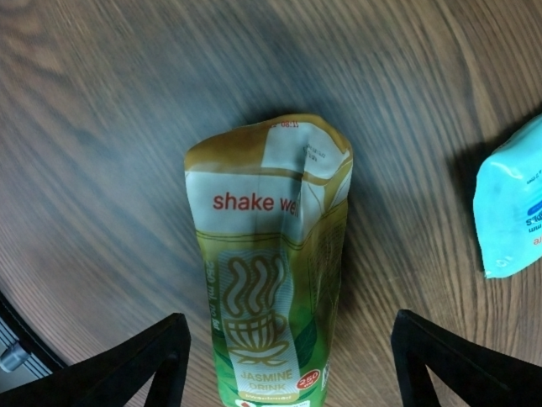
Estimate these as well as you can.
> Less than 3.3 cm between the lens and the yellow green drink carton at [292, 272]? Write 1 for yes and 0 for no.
0
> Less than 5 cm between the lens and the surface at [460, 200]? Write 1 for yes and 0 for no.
0
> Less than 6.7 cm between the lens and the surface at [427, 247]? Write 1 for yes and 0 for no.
0
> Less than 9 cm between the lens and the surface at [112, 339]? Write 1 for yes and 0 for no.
0
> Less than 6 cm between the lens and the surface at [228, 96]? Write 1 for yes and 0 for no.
0
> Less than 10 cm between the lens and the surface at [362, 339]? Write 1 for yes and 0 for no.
0
